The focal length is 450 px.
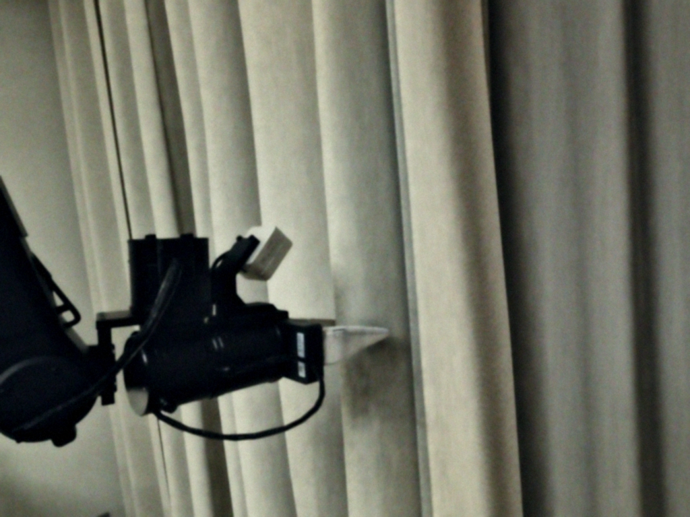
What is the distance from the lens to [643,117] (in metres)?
0.456

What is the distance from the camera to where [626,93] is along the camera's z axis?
1.345 ft

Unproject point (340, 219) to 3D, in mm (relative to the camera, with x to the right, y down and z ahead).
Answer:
(-4, -37, 432)

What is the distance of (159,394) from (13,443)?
63.84 inches

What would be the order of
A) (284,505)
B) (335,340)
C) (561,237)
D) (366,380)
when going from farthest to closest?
(284,505) > (561,237) > (366,380) > (335,340)

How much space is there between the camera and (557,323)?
49.1 centimetres

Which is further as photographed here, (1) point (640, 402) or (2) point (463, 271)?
(1) point (640, 402)

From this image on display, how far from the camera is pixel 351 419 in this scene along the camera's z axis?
452 mm

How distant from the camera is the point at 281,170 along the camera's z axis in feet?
1.933

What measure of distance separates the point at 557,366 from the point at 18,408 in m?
0.487

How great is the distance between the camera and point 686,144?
0.437m

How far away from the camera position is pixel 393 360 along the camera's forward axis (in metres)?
0.450

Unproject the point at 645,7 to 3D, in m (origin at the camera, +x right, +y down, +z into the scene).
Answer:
(0.297, -0.248, 0.445)

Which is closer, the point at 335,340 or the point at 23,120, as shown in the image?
the point at 335,340

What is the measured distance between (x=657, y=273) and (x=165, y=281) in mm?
477

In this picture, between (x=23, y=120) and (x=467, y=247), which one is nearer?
(x=467, y=247)

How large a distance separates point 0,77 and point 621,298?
72.52 inches

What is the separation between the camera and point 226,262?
370mm

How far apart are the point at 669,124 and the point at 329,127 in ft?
1.106

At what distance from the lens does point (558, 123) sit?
18.34 inches

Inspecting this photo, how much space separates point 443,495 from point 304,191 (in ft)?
1.245

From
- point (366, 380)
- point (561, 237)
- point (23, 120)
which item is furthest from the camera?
point (23, 120)

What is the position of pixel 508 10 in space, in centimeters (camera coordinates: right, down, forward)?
(17.0, -25.9, 47.0)
